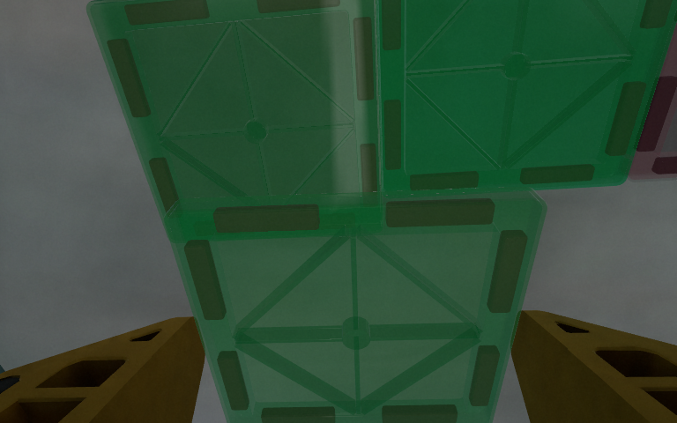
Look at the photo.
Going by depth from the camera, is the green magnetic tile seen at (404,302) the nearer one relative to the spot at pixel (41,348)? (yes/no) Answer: Yes.
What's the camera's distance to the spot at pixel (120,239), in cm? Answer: 14.1 cm.
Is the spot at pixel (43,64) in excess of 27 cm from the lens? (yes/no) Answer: No.
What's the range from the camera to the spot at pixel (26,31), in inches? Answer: 4.2 in.
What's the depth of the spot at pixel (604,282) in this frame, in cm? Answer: 14.4 cm.
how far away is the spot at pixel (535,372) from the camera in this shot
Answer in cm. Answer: 8.4 cm.
